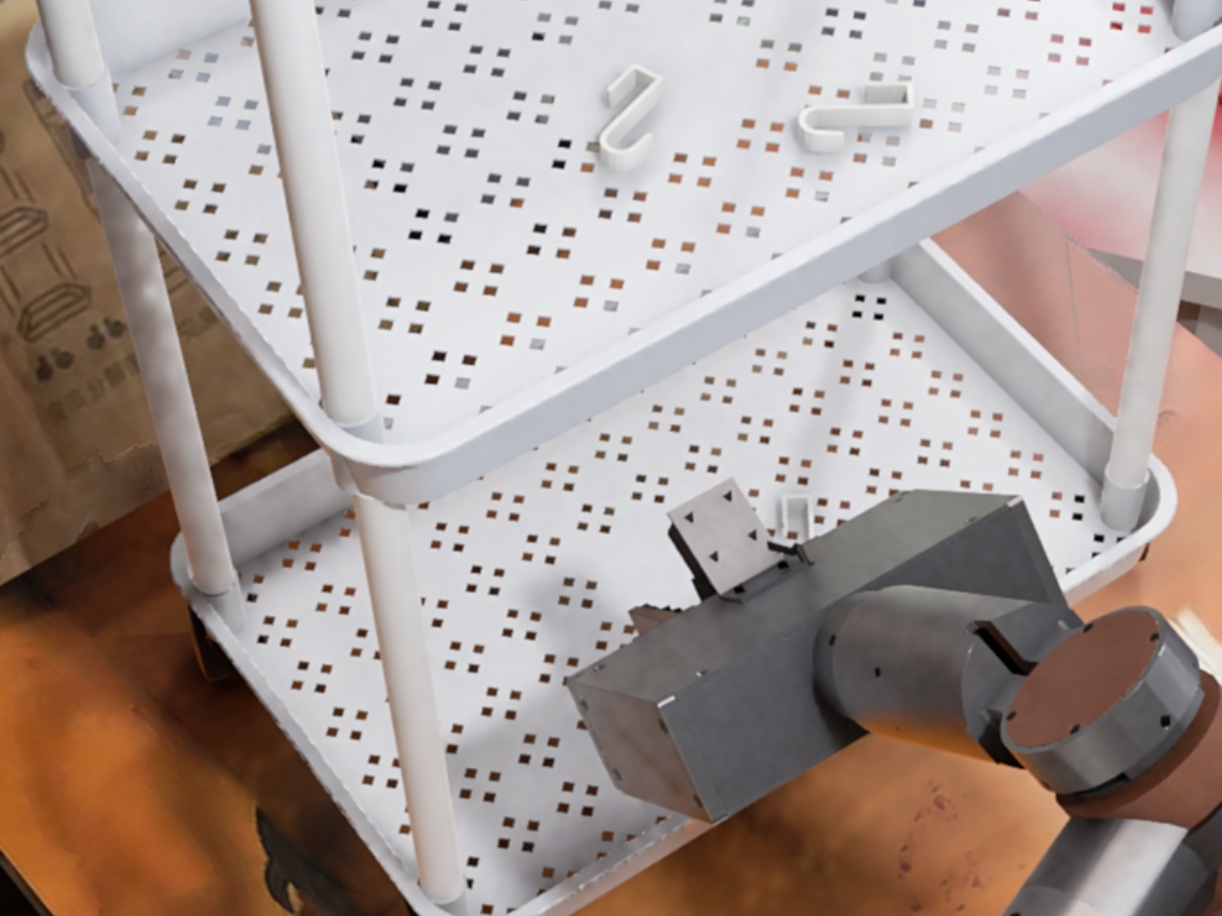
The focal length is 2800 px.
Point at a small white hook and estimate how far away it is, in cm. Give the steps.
Pixel: (900, 119)
Edges: (799, 138), (913, 94)
Span in pixels = √((913 - 799)² + (138 - 94)²) = 122 px
Real span ≈ 4.2 cm
Depth = focal length × real span / span in pixels = 2800 × 4.2 / 122 = 96.4 cm
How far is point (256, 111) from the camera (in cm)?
95.1
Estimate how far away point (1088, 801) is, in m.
0.77
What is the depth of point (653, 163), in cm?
93.7
